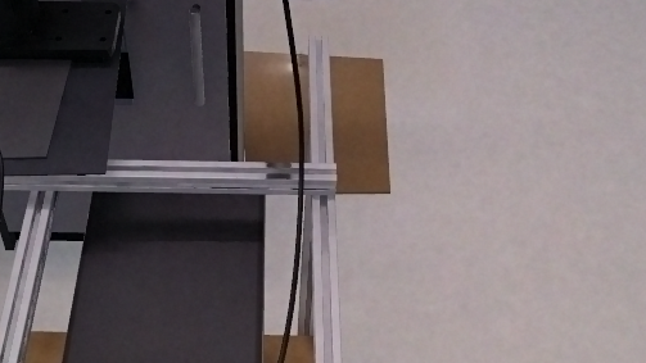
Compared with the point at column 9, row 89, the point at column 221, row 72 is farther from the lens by 33 cm.
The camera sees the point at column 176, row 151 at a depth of 127 cm.
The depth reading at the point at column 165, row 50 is 115 cm.
